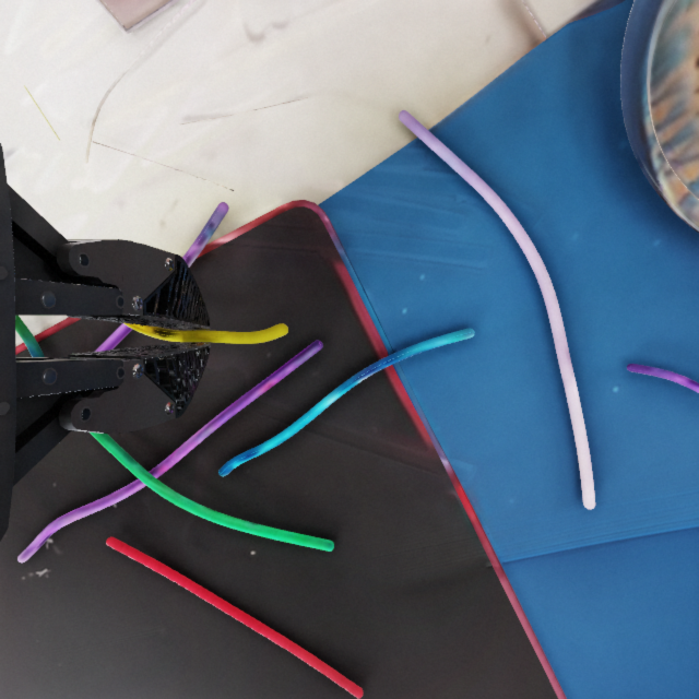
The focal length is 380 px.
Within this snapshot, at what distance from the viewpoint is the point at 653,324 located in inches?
8.41

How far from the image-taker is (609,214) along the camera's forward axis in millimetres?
211

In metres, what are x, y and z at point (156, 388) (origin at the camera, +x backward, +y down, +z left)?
(-0.137, 0.014, 0.069)

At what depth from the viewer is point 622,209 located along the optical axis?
0.690 ft

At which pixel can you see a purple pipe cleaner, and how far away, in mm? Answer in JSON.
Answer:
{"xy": [157, 472], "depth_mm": 236}

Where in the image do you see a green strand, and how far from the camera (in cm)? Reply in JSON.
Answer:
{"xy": [203, 510], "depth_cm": 23.0}

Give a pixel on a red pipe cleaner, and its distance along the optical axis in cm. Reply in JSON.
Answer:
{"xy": [187, 584], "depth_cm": 24.4}

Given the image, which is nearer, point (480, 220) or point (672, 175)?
point (672, 175)

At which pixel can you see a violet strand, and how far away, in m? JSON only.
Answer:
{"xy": [642, 370], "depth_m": 0.210}

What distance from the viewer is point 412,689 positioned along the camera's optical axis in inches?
9.55

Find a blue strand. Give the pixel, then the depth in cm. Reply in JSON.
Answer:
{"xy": [312, 413], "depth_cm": 22.8}

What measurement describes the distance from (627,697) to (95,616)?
0.343 metres

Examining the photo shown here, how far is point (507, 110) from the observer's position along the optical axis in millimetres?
216

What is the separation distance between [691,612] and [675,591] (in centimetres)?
1.6

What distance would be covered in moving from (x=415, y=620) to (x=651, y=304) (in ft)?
0.767

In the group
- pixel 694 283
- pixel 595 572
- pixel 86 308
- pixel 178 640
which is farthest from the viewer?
pixel 178 640

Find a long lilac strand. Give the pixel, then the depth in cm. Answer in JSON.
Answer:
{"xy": [493, 198], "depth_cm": 21.5}

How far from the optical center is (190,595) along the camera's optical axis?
0.819 ft

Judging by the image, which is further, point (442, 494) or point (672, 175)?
point (442, 494)

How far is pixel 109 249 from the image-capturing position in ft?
0.367

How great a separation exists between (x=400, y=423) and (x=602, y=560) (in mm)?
145

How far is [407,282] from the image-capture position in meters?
0.230

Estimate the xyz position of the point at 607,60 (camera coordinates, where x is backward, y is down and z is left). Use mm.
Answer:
(-206, -156, -139)
